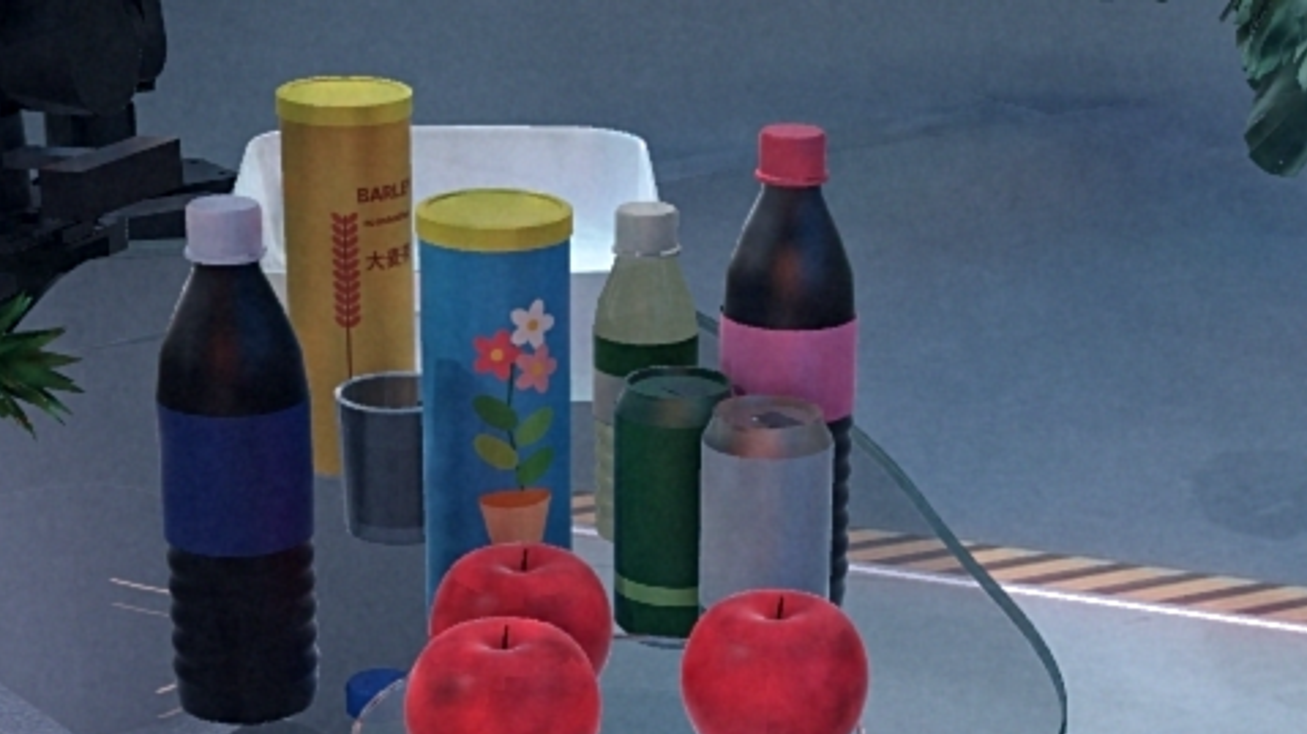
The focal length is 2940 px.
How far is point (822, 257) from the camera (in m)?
1.30
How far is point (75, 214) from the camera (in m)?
1.46
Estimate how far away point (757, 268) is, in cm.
130.3
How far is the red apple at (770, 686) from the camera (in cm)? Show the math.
Actual size: about 7.5 cm
Endpoints: (682, 686), (869, 686)
Size in the image = 869 - 682 = 187 px
Depth = focal length * actual size / size in the image = 2940 * 7.5 / 187 = 117.9 cm
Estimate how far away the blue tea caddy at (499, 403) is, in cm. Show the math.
Actual size: about 6.4 cm
Endpoints: (422, 403), (569, 403)
Size in the image = 569 - 422 = 147 px
Depth = focal length * actual size / size in the image = 2940 * 6.4 / 147 = 128.0 cm
